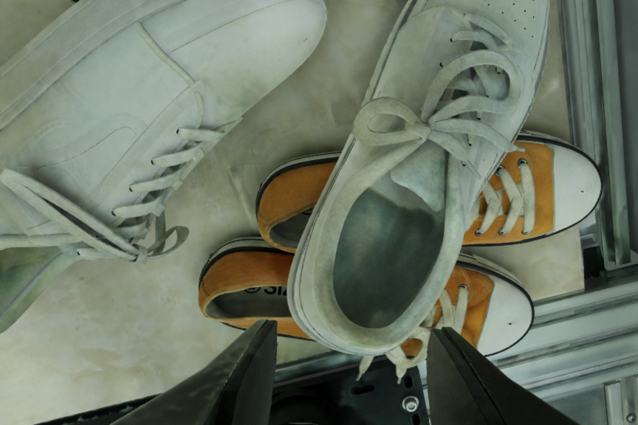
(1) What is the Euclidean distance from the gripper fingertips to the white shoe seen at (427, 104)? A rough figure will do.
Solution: roughly 17 centimeters
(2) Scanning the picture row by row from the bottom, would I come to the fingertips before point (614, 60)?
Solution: yes
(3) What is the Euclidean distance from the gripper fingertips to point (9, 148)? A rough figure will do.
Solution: roughly 27 centimeters
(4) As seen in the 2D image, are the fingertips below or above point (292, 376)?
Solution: above
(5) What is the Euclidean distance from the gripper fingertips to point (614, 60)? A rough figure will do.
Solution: roughly 42 centimeters
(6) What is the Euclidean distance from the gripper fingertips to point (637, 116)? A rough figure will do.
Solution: roughly 43 centimeters
